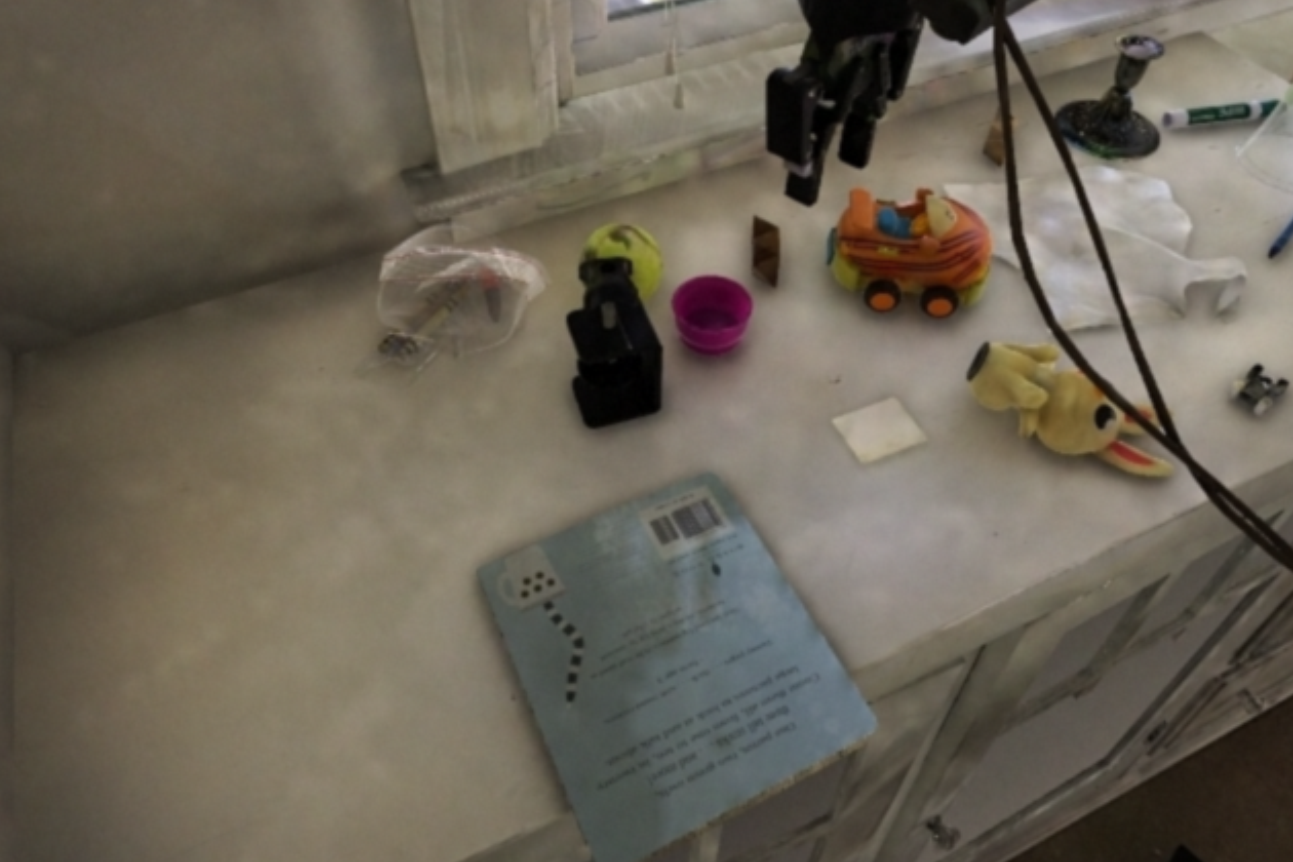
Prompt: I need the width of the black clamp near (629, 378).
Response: Approximately 54 millimetres.

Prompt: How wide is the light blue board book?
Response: Approximately 159 millimetres.

